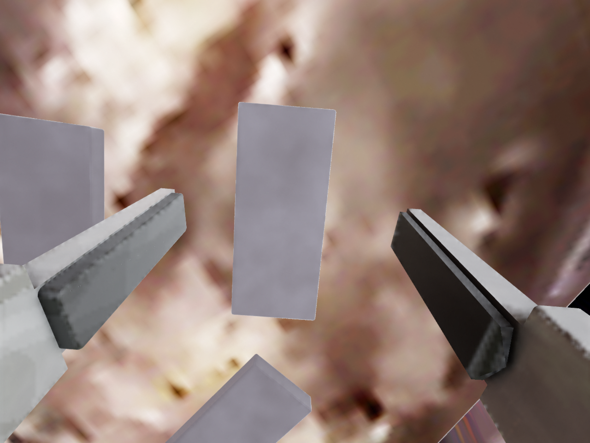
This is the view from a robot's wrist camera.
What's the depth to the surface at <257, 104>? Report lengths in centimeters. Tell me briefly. About 10.1 centimetres from the camera.
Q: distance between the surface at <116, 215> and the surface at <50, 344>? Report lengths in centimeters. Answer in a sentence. I'd say 2.8 centimetres.
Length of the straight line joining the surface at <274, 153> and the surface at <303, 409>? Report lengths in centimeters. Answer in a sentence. That's roughly 12.1 centimetres.
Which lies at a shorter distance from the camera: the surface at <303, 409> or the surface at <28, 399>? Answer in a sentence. The surface at <28, 399> is closer.
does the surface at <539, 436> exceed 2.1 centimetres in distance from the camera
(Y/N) Y
